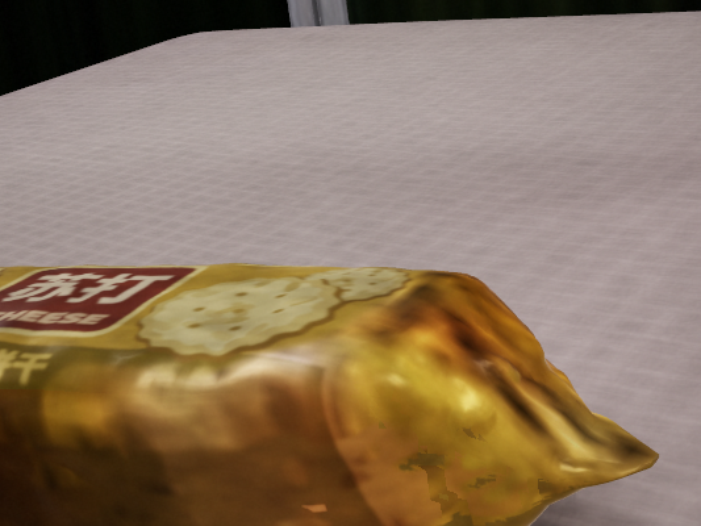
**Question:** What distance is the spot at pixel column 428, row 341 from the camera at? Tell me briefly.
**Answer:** Looks like 177 mm.

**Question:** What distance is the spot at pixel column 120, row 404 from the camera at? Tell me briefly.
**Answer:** Looks like 176 mm.

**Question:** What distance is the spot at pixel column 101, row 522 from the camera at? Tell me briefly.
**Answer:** Looks like 184 mm.

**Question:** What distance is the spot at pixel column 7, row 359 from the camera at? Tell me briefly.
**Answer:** Looks like 188 mm.

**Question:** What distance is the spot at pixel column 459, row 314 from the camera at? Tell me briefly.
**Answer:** Looks like 186 mm.

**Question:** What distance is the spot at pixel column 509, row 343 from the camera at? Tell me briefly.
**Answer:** Looks like 188 mm.

